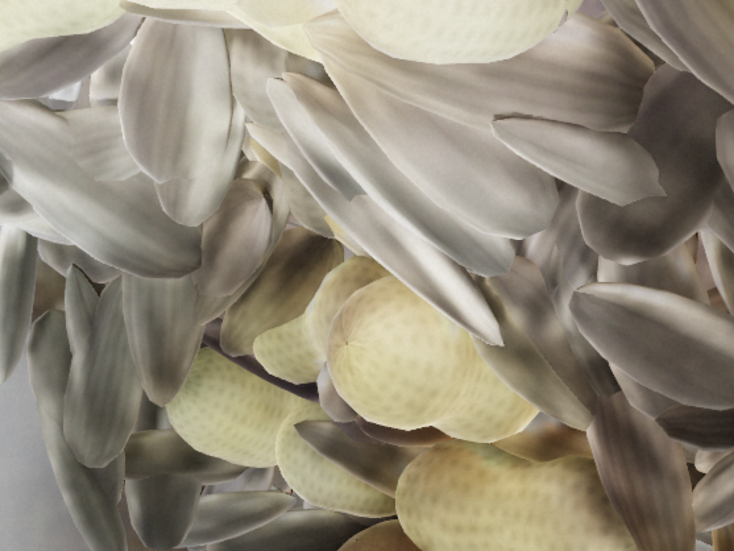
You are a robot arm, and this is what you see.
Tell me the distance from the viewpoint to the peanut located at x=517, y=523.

roughly 9.9 centimeters

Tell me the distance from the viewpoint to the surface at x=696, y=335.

roughly 7.5 centimeters

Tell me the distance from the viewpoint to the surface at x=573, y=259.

roughly 8.1 centimeters

